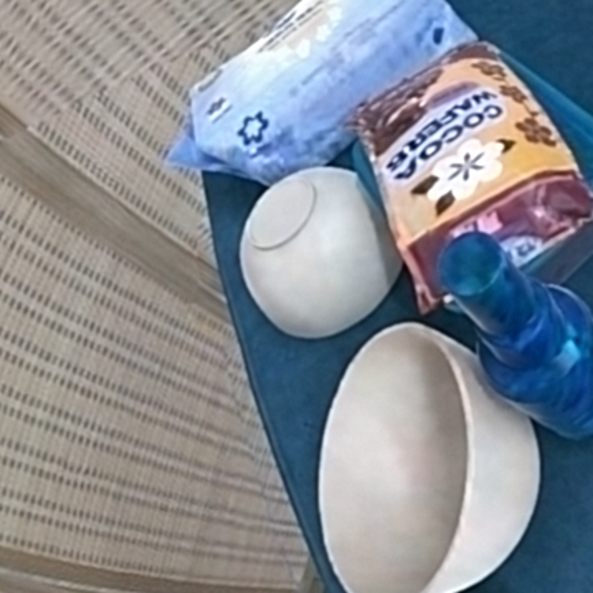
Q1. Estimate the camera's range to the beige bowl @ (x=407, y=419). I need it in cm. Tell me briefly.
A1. Close to 26.2 cm.

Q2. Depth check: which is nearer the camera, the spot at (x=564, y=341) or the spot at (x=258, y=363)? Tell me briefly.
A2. The nearer one is the spot at (x=564, y=341).

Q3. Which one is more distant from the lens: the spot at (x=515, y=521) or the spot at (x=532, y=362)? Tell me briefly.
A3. The spot at (x=515, y=521) is further.

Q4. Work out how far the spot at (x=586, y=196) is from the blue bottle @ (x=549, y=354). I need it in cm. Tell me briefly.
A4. Approximately 8.8 cm.

